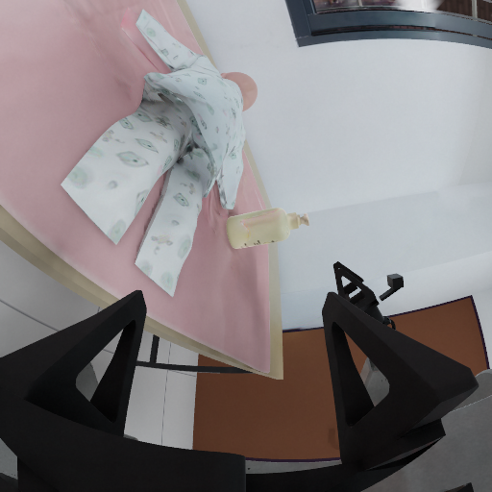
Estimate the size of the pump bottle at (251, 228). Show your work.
Actual size: about 12.6 cm
Edge pixels: (226, 233), (287, 222)
Size in the image = sqrt((287 - 226)^2 + (233 - 222)^2) = 62 px
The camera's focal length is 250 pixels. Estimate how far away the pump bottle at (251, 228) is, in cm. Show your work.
Distance from the camera = focal length * actual size / size in the image = 250 * 12.6 / 62 = 50.8 cm
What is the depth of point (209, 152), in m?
0.36
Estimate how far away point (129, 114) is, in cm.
24.4
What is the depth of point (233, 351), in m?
0.44
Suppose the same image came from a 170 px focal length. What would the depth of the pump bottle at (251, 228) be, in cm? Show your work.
Distance from the camera = focal length * actual size / size in the image = 170 * 12.6 / 62 = 34.5 cm
